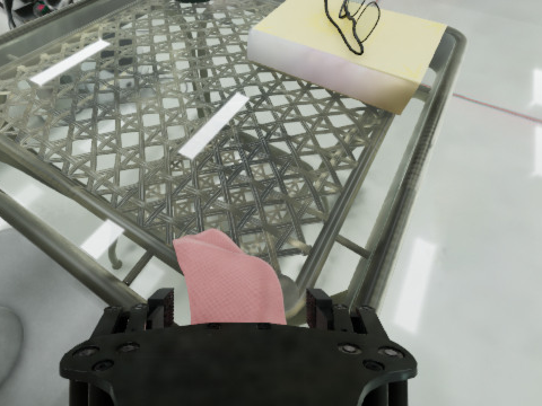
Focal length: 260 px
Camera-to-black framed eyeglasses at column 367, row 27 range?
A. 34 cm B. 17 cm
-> A
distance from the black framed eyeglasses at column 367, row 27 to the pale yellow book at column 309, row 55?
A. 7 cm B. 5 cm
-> A
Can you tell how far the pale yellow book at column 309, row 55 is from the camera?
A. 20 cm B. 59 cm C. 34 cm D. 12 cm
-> C
